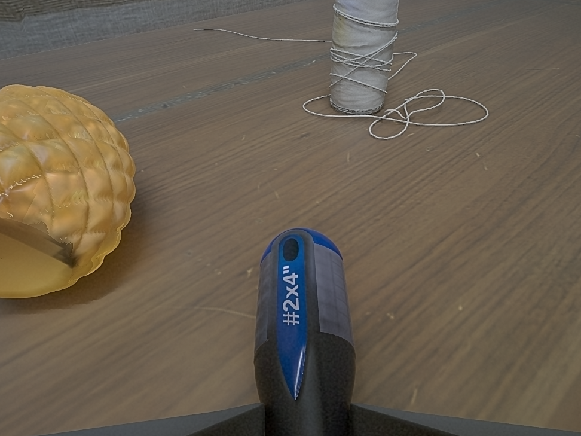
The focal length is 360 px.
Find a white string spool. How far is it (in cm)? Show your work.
Position in the image: (355, 17)
Endpoints: (331, 43), (393, 48)
Apparent span = √((393 − 331)² + (48 − 43)²) = 62 px
Real span ≈ 5.1 cm
Depth = focal length × real span / apparent span = 360 × 5.1 / 62 = 29.6 cm
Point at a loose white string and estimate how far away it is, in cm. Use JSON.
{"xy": [431, 125], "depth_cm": 30.6}
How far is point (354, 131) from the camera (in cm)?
30.3
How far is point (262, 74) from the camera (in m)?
0.406
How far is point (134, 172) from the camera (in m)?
0.198
